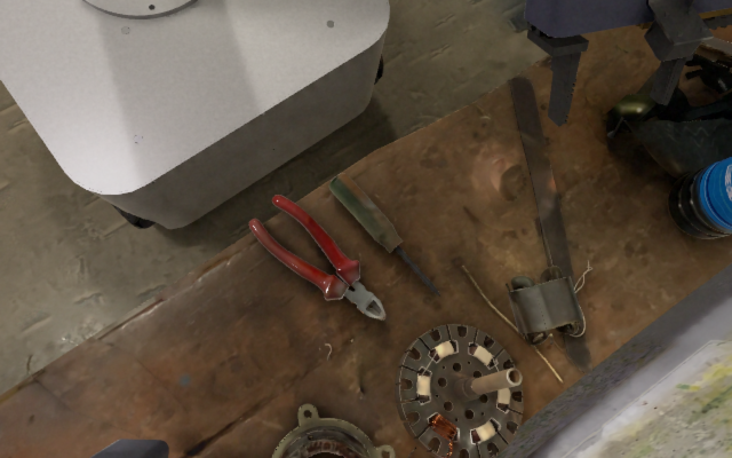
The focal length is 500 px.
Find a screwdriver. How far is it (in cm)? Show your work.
Position in the image: (349, 199)
Endpoints: (334, 177), (440, 294)
Size in pixels = √((440 - 334)² + (294 - 177)²) = 158 px
Real size ≈ 16.6 cm
Distance = focal length × real size / size in pixels = 500 × 16.6 / 158 = 52.5 cm
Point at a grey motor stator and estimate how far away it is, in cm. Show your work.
Position in the image: (450, 428)
Endpoints: (459, 324), (459, 454)
Size in pixels = 454 - 324 = 130 px
Real size ≈ 12.6 cm
Distance = focal length × real size / size in pixels = 500 × 12.6 / 130 = 48.5 cm
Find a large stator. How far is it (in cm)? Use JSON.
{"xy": [304, 441], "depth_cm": 46.9}
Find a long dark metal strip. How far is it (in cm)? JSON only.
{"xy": [548, 205], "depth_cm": 56.8}
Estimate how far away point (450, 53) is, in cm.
112.0
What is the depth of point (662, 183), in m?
0.587
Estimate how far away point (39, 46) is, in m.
0.719
